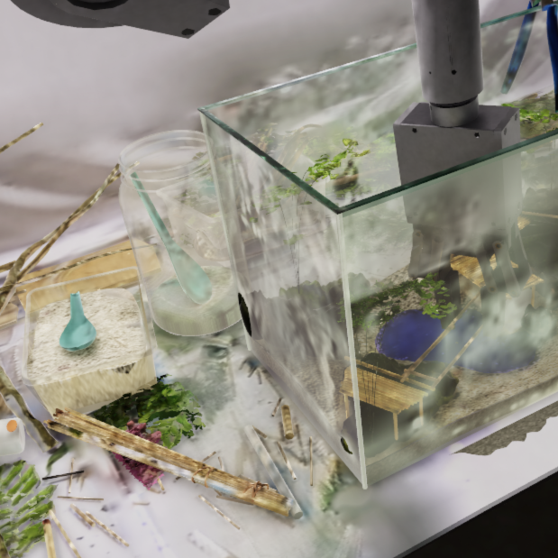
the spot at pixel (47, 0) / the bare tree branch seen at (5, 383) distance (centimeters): 56.3
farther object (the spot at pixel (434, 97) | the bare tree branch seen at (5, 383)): bare tree branch seen at (5, 383)
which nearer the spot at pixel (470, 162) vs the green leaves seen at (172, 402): spot at pixel (470, 162)
